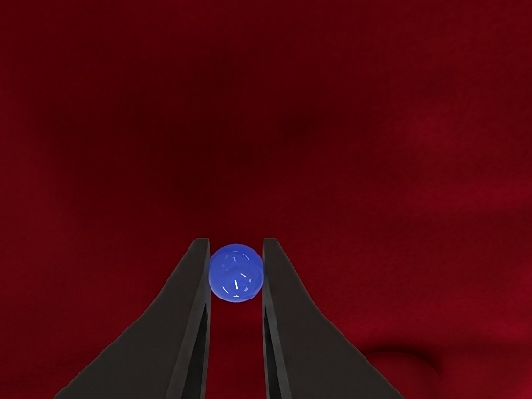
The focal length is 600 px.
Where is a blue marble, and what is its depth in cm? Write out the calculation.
Pixel: (246, 274)
Edges: (236, 244), (236, 302)
Size in pixels = 302 - 244 = 58 px
Actual size ≈ 1.3 cm
Depth = focal length × actual size / size in pixels = 600 × 1.3 / 58 = 13.4 cm
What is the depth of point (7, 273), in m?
0.221
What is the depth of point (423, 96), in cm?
16.9
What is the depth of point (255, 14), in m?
0.156
